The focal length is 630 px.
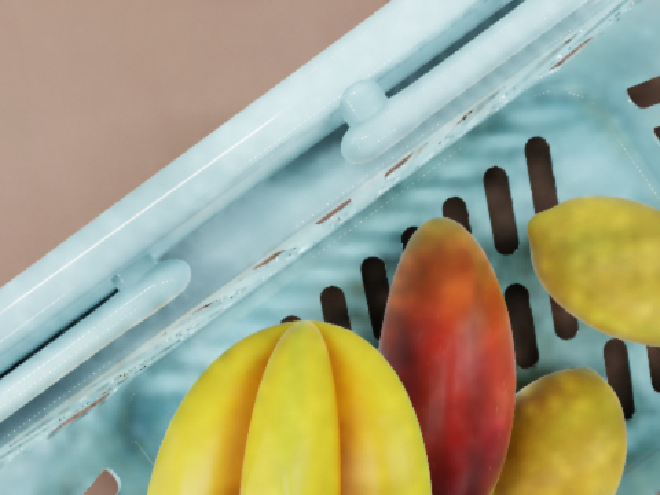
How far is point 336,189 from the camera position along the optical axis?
0.110 m

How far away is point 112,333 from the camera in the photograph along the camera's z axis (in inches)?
3.90

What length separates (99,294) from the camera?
0.353ft

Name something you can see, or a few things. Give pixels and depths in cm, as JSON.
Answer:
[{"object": "yellow lemon", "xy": [585, 260], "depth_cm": 23.2}]

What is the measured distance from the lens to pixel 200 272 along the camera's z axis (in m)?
0.111

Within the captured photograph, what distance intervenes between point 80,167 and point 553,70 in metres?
0.202

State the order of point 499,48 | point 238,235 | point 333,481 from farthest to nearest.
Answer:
point 333,481 → point 238,235 → point 499,48

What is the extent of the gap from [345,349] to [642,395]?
0.183 metres

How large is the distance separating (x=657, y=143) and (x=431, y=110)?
0.198 m

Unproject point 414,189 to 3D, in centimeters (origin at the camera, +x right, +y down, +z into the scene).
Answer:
(3.7, -2.5, 27.3)

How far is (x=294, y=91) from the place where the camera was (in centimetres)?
9.2

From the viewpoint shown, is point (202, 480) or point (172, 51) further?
point (172, 51)

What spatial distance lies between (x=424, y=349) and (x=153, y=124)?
0.153 meters

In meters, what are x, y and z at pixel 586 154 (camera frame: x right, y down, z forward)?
(0.112, -0.041, 0.271)

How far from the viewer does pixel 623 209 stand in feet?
0.776

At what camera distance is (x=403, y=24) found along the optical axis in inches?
3.58

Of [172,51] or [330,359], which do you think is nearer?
[330,359]

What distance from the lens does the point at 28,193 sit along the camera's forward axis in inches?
11.04
